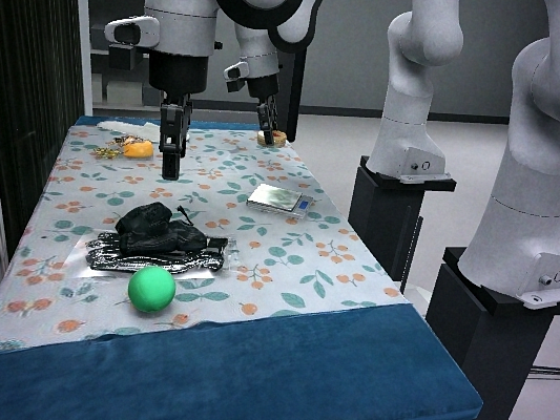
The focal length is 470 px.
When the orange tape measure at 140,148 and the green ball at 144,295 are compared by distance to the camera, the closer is the green ball.
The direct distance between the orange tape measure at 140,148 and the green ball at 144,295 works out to 0.609 m.
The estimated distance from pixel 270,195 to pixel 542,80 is 0.551 m.
